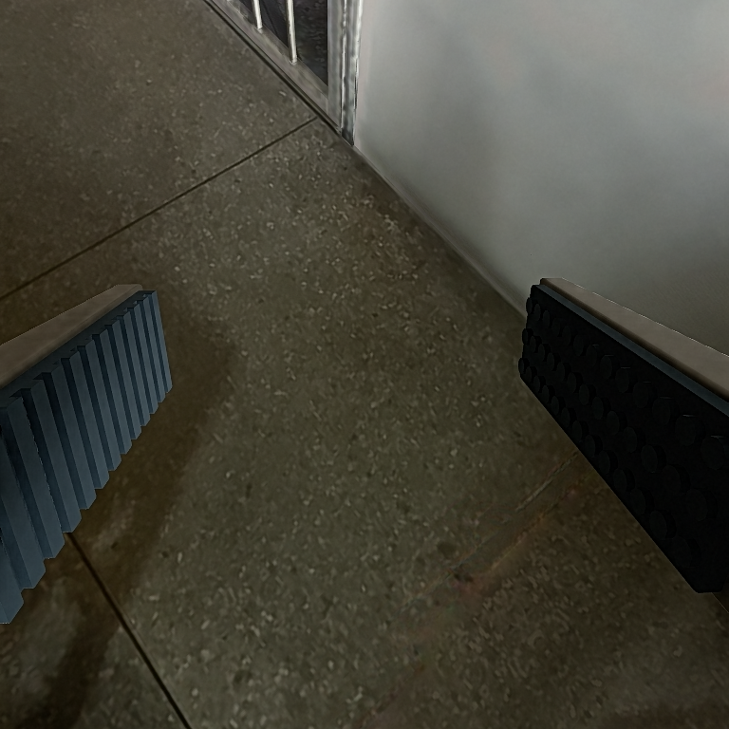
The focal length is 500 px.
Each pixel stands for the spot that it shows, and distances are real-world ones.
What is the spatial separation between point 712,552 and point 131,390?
0.077 meters

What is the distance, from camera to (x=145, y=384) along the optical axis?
0.084 meters

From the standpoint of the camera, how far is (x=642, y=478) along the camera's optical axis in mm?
60

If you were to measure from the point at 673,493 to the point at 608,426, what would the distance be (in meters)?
0.014

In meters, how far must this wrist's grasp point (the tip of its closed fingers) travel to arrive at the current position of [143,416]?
0.042

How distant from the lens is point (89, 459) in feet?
0.215

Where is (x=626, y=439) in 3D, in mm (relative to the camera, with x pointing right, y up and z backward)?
(32, -9, -62)

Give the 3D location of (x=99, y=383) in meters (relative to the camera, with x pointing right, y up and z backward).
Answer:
(-0.035, -0.003, -0.067)

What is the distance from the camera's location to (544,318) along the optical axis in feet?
0.280

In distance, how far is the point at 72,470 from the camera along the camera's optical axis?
0.061 m

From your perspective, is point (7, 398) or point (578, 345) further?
point (578, 345)

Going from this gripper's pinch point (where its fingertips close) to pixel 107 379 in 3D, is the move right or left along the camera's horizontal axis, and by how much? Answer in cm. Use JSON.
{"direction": "left", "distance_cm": 3.2}

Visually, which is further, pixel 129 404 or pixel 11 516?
pixel 129 404

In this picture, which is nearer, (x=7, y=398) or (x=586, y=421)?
(x=7, y=398)

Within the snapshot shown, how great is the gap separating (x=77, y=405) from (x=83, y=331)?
1.2 centimetres

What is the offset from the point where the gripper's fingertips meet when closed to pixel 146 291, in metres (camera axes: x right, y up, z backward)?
(-0.034, 0.004, 0.015)

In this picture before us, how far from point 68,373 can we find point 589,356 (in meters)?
0.068

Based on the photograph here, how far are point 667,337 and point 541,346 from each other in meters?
0.024

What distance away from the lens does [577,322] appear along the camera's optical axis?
0.076 m

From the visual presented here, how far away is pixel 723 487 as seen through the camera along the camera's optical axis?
47 millimetres

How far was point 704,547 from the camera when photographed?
50 millimetres

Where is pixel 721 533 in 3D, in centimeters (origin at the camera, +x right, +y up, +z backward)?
(3.4, -1.6, -4.8)

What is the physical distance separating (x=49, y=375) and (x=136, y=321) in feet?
0.082

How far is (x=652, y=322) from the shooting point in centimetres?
6.9
